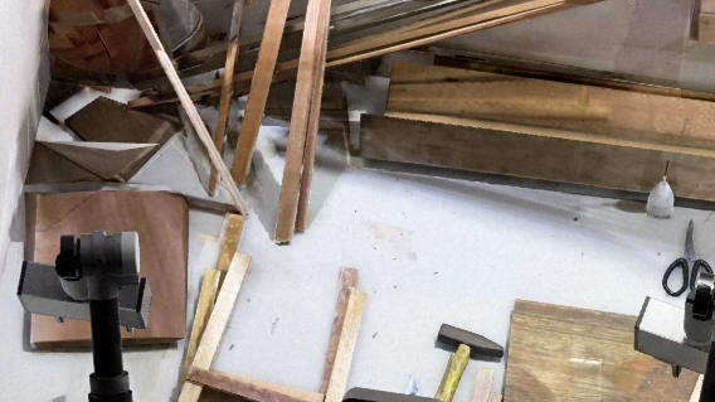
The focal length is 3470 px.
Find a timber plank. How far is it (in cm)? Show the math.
Position in the image: (446, 96)
Edges: (549, 135), (556, 82)
Size in the image = sqrt((556 - 549)^2 + (135 - 82)^2) = 53 px
Physical size: about 7.2 cm
Distance from the camera = focal length * physical size / size in the image = 3470 * 7.2 / 53 = 471.4 cm
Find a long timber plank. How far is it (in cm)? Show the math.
Position in the image: (517, 149)
Edges: (534, 178), (540, 136)
Size in the image = sqrt((540 - 534)^2 + (178 - 136)^2) = 42 px
Physical size: about 5.7 cm
Distance from the camera = focal length * physical size / size in the image = 3470 * 5.7 / 42 = 470.9 cm
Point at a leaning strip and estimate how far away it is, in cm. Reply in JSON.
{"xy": [246, 131], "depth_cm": 456.6}
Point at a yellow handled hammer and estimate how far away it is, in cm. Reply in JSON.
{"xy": [481, 343], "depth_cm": 444.1}
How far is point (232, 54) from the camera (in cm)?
456.4
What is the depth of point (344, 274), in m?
4.520
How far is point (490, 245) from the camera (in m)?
4.549
